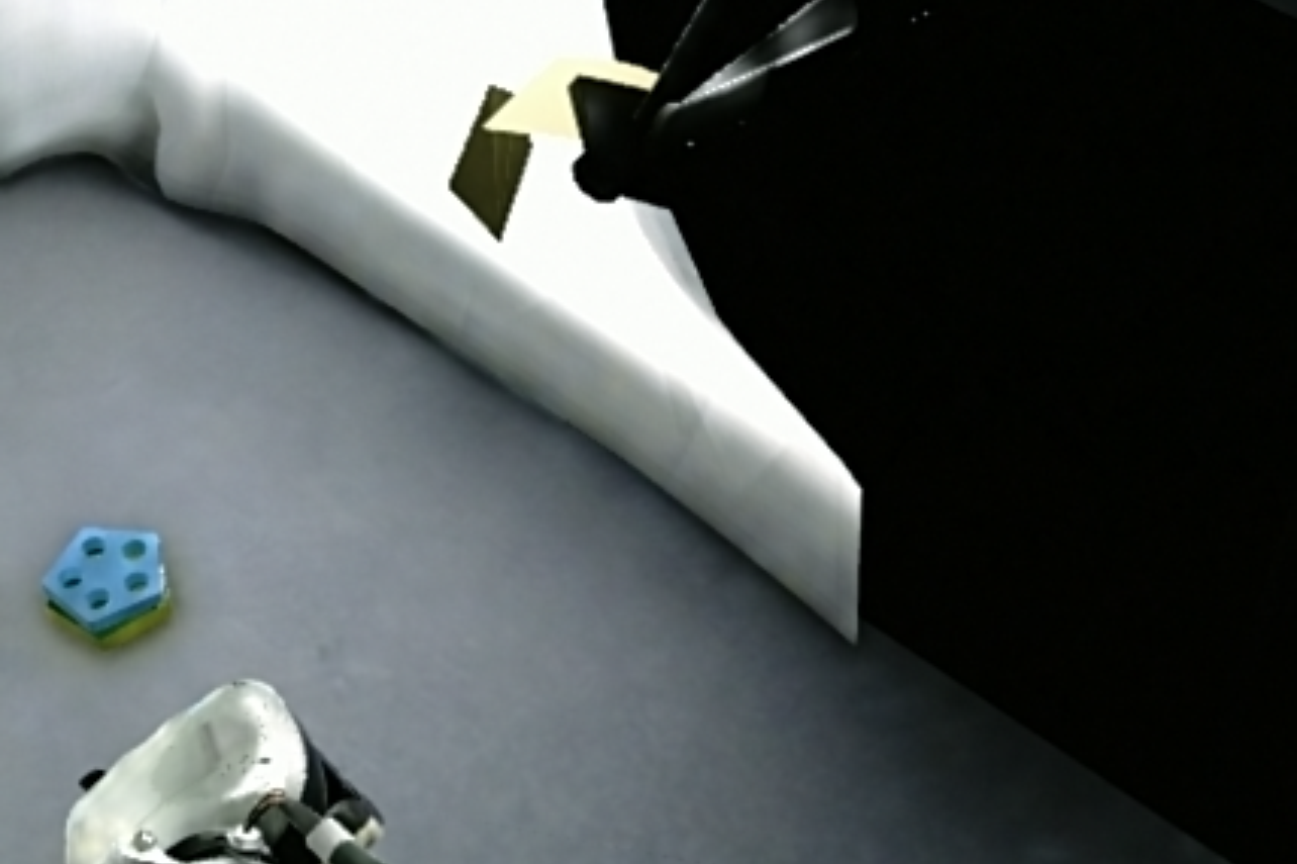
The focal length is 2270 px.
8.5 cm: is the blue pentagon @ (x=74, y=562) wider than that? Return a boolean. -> False
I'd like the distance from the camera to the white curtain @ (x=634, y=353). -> The white curtain @ (x=634, y=353) sits about 104.7 cm away.
